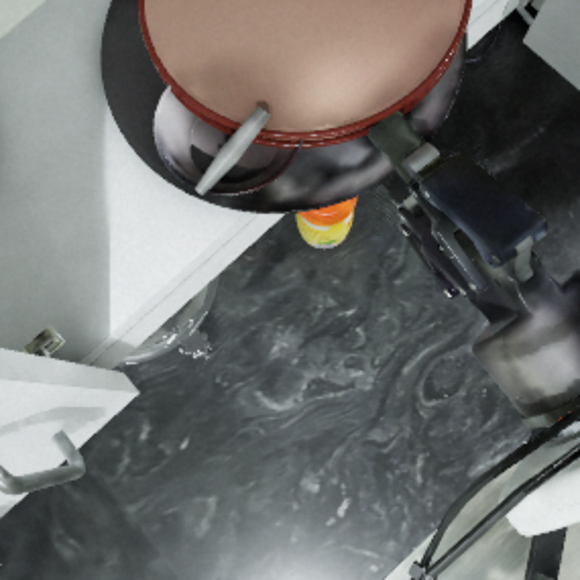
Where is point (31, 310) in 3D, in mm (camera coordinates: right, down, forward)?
(-161, 12, 410)

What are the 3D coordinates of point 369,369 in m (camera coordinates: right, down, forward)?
(0.099, 0.100, 0.924)

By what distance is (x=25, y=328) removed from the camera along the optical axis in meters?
0.409

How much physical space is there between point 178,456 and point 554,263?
55.8 cm

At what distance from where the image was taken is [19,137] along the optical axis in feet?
1.411

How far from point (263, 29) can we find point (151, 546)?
2.357ft

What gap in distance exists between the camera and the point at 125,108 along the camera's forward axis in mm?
417

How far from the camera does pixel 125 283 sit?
1.349 feet

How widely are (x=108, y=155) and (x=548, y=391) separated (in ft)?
0.941

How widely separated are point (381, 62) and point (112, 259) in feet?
0.650

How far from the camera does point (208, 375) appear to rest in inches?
36.57

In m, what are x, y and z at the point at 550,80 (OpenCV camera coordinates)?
(0.364, -0.300, 0.983)

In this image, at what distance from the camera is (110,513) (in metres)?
0.903

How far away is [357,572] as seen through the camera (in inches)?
34.81

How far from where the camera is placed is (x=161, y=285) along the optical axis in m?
0.410

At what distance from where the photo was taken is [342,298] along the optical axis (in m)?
0.941

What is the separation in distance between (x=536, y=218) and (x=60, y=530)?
0.793 metres

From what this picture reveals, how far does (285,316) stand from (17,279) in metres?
0.551
